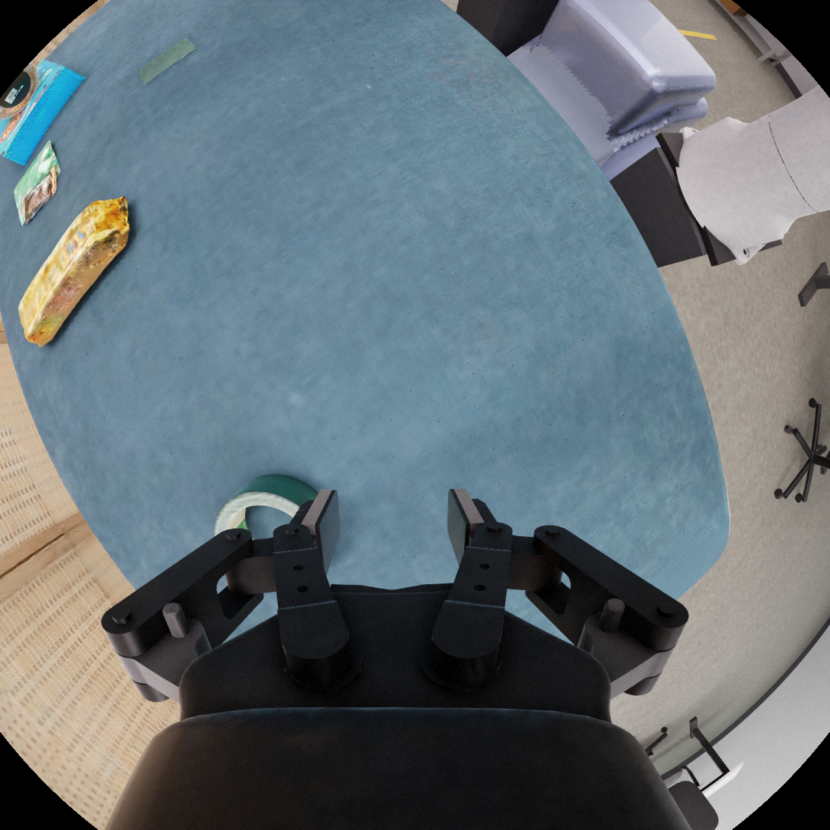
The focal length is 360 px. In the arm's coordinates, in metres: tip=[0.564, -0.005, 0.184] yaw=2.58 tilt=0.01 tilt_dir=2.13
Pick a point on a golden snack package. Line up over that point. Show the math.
Golden snack package: pixel (102, 227)
Going straight down, the gripper lands at: (393, 435)
Error right in the picture ≈ -0.284 m
Error up in the picture ≈ 0.208 m
Picture right, in the arm's axes = (cos(yaw), sin(yaw)) = (cos(2.58), sin(2.58)) = (-0.846, 0.533)
Picture up, in the arm's axes = (-sin(yaw), cos(yaw)) = (-0.533, -0.846)
Move = error right · picture right + error up · picture up = -0.284 · (-0.846, 0.533) + 0.208 · (-0.533, -0.846) = (0.129, -0.327) m
New position = tip + move = (0.564, -0.005) + (0.129, -0.327) = (0.693, -0.332) m
Distance to move = √(0.129² + (-0.327)²) = 0.352 m
Lined up already (within 0.02 m)? 0.352 ≥ 0.02, so no
